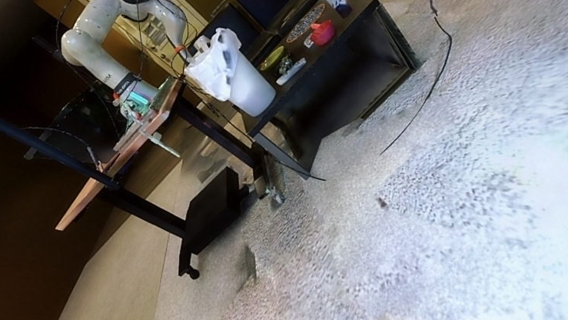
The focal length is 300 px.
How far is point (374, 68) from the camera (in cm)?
171.1
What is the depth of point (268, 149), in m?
1.373
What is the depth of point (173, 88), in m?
1.469
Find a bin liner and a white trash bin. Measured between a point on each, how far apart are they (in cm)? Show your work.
Bin liner: pixel (221, 77), depth ≈ 118.2 cm
White trash bin: pixel (254, 93), depth ≈ 127.9 cm
Difference in the image plane ≈ 11.9 cm
Depth difference = 127.9 - 118.2 = 9.7 cm
Distance = sqrt(difference in the image plane^2 + depth difference^2) = sqrt(11.9^2 + 9.7^2) = 15.4 cm
